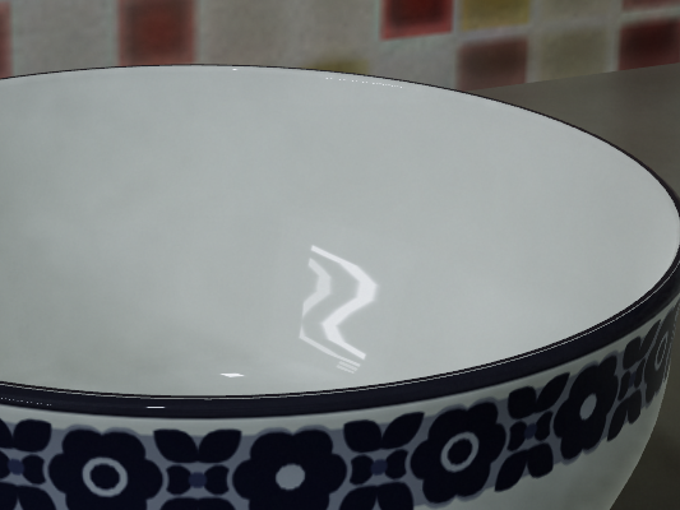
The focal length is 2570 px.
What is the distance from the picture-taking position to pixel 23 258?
46.9 centimetres

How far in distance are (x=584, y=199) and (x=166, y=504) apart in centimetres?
12.6

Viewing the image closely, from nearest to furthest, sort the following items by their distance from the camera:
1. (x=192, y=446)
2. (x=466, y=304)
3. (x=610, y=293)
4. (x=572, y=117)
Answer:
(x=192, y=446), (x=610, y=293), (x=466, y=304), (x=572, y=117)

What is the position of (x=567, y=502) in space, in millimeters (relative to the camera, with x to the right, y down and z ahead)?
(32, 35, 368)

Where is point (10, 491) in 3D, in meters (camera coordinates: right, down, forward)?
(-0.044, 0.032, 0.343)

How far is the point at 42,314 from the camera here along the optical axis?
0.470 m

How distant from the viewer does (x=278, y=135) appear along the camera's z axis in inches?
18.68

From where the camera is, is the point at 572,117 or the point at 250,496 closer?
the point at 250,496

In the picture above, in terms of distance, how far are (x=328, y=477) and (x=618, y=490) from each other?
63mm

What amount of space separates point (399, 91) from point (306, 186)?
26 mm

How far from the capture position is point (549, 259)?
44.9 cm

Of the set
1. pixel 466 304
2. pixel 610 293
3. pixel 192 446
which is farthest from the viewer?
pixel 466 304

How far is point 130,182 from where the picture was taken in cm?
47.6

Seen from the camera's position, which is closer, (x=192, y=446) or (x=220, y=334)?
(x=192, y=446)

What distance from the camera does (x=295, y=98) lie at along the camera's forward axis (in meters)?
0.473

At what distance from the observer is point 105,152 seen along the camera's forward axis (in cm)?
47.3

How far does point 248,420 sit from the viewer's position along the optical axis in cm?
33.3

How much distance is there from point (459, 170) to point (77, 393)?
143 mm

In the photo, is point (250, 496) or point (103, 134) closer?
point (250, 496)

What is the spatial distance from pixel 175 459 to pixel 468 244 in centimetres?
13.8

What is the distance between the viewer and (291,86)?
47.3cm

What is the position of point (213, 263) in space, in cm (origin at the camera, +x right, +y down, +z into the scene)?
(-2.4, 0.2, 47.9)

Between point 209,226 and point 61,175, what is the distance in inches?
1.16
